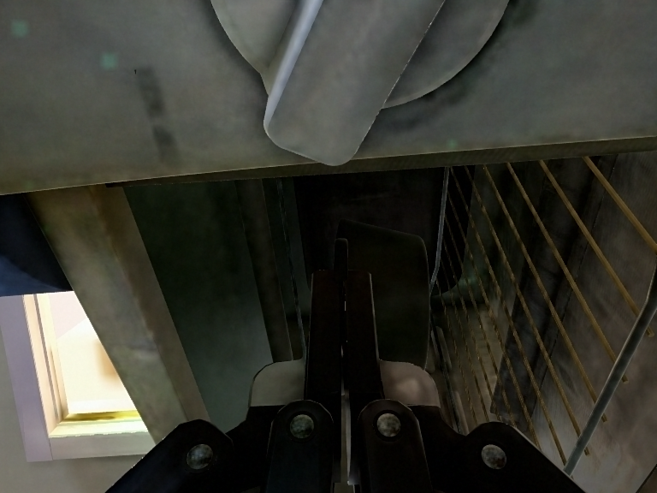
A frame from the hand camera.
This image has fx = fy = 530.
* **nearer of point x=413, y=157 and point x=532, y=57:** Point x=532, y=57
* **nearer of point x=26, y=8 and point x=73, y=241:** Point x=26, y=8
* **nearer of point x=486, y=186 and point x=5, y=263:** Point x=5, y=263
